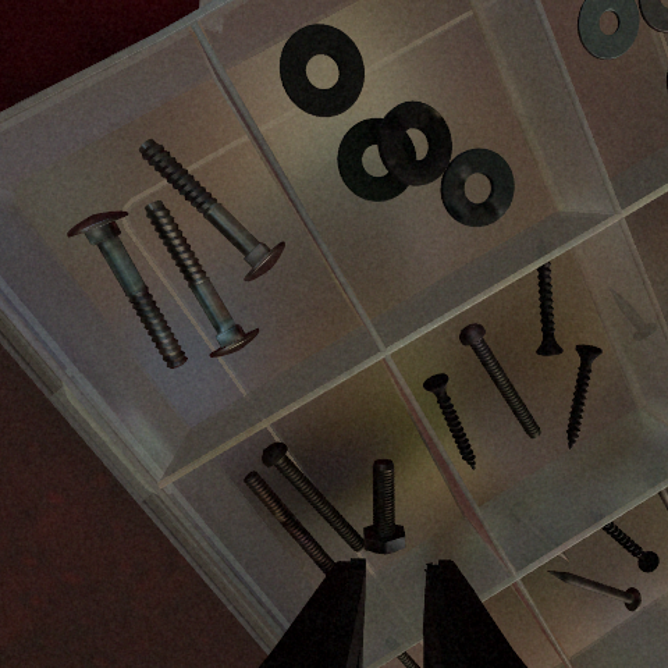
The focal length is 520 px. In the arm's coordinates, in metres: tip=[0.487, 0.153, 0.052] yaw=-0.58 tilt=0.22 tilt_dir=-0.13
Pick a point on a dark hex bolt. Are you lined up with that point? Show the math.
Dark hex bolt: at (383, 525)
Spot straight below the gripper: (369, 486)
Error right in the image: about 0.002 m
Error up in the image: about -0.006 m
Image right, in the arm's axes = (cos(yaw), sin(yaw)) = (cos(-0.58), sin(-0.58)) = (0.836, -0.548)
Image up, in the arm's axes = (-sin(yaw), cos(yaw)) = (0.548, 0.836)
Move = error right * image right + error up * image up = 0.002 * (0.836, -0.548) + (-0.006) * (0.548, 0.836) = (-0.002, -0.006) m
Goal = tip + move = (0.487, 0.153) + (-0.002, -0.006) = (0.485, 0.147) m
Distance to move = sqrt((-0.002)^2 + (-0.006)^2) = 0.006 m
Lined up (within 0.02 m)? 0.006 < 0.02, so yes
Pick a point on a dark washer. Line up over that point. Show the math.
Dark washer: at (362, 181)
Spot straight below the gripper: (369, 486)
Error right in the image: about -0.004 m
Error up in the image: about 0.072 m
Image right, in the arm's axes = (cos(yaw), sin(yaw)) = (cos(-0.58), sin(-0.58)) = (0.836, -0.548)
Image up, in the arm's axes = (-sin(yaw), cos(yaw)) = (0.548, 0.836)
Move = error right * image right + error up * image up = -0.004 * (0.836, -0.548) + 0.072 * (0.548, 0.836) = (0.036, 0.062) m
Goal = tip + move = (0.487, 0.153) + (0.036, 0.062) = (0.523, 0.215) m
Distance to move = sqrt(0.036^2 + 0.062^2) = 0.072 m
Already lined up (within 0.02 m)? 0.072 >= 0.02, so no
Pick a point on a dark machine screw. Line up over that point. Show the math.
Dark machine screw: at (277, 504)
Spot straight below the gripper: (369, 486)
Error right in the image: about -0.022 m
Error up in the image: about -0.001 m
Image right, in the arm's axes = (cos(yaw), sin(yaw)) = (cos(-0.58), sin(-0.58)) = (0.836, -0.548)
Image up, in the arm's axes = (-sin(yaw), cos(yaw)) = (0.548, 0.836)
Move = error right * image right + error up * image up = -0.022 * (0.836, -0.548) + (-0.001) * (0.548, 0.836) = (-0.019, 0.011) m
Goal = tip + move = (0.487, 0.153) + (-0.019, 0.011) = (0.468, 0.164) m
Distance to move = sqrt((-0.019)^2 + 0.011^2) = 0.022 m
Already lined up (within 0.02 m)? 0.022 >= 0.02, so no
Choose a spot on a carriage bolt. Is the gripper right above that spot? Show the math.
Carriage bolt: at (185, 183)
Spot straight below the gripper: (369, 486)
Error right in the image: about -0.037 m
Error up in the image: about 0.070 m
Image right, in the arm's axes = (cos(yaw), sin(yaw)) = (cos(-0.58), sin(-0.58)) = (0.836, -0.548)
Image up, in the arm's axes = (-sin(yaw), cos(yaw)) = (0.548, 0.836)
Move = error right * image right + error up * image up = -0.037 * (0.836, -0.548) + 0.070 * (0.548, 0.836) = (0.007, 0.079) m
Goal = tip + move = (0.487, 0.153) + (0.007, 0.079) = (0.494, 0.232) m
Distance to move = sqrt(0.007^2 + 0.079^2) = 0.079 m
Lined up (within 0.02 m)? 0.079 >= 0.02, so no
